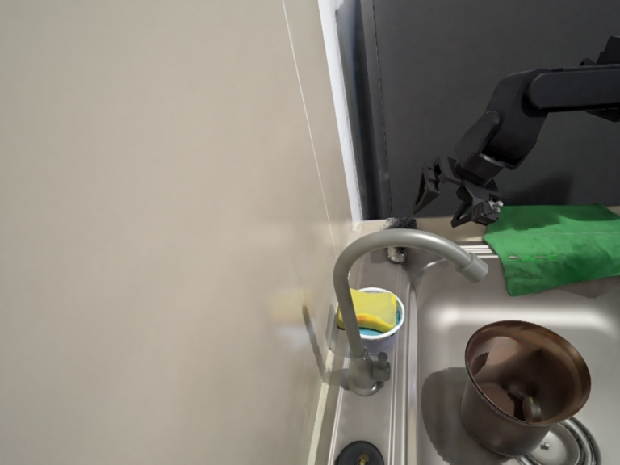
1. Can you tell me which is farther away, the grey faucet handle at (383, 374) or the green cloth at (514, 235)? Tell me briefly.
Looks like the green cloth.
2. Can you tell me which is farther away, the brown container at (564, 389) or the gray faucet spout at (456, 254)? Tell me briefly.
Looks like the brown container.
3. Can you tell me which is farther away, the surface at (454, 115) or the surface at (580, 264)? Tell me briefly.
Looks like the surface at (454, 115).
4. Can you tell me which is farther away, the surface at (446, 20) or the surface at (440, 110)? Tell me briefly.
Looks like the surface at (440, 110).
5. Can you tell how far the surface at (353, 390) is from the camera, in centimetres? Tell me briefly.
Estimated at 53.0 cm.
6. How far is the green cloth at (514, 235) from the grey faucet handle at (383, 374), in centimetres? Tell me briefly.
Approximately 40.9 cm.
